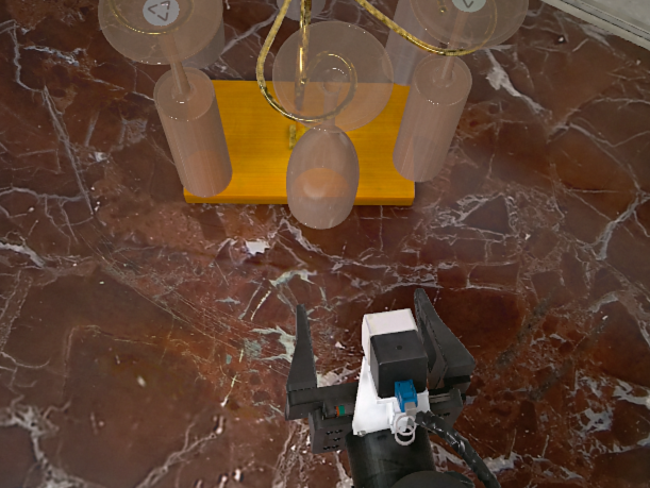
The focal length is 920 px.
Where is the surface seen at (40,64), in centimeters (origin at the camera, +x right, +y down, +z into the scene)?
(-27.5, -17.4, 90.0)

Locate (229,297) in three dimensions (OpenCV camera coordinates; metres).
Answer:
(-0.086, 0.048, 0.830)

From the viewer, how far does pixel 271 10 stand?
0.93m

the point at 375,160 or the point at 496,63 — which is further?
the point at 496,63

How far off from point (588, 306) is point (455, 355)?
0.850 ft

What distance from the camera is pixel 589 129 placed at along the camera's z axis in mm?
893

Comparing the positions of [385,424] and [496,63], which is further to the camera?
[496,63]

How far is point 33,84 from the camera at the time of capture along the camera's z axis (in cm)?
89.3

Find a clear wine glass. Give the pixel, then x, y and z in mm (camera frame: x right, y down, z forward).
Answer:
[340, 64], at (9, -102, 523)

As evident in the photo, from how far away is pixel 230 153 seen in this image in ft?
2.79

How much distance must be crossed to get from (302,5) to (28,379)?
1.330ft

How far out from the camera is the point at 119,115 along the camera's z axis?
0.89 meters

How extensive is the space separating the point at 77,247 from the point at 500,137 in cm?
41.2

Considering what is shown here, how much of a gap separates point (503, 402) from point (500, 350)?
0.154 feet

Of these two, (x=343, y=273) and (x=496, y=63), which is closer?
(x=343, y=273)

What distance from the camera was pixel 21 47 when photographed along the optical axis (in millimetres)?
906

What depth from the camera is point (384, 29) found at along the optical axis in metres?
0.92

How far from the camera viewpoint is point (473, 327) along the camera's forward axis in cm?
82.7
